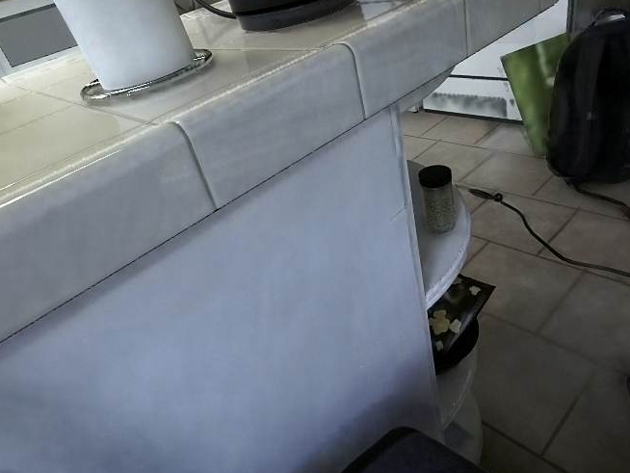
I'm trying to figure out if the black kettle stand at (301,14) or the point at (200,311) is closer to the camera. Which? Answer: The closer one is the point at (200,311).
Where along the depth axis is the jar at (435,200), counting from the camera? Answer: 24.9 in, roughly.
Measure the straight-line distance from the jar at (435,200) to the black kettle stand at (301,14). Answer: About 11.6 in apart.
Depth-wise, which is further back, the point at (236,257) or the metal paper towel holder at (204,61)? Answer: The metal paper towel holder at (204,61) is deeper.
Which is further into the scene, the point at (605,402) or the point at (252,135)? Answer: The point at (605,402) is further away.
how far away is the point at (102,386) from the camera in this shot Answer: 12.4 in from the camera.
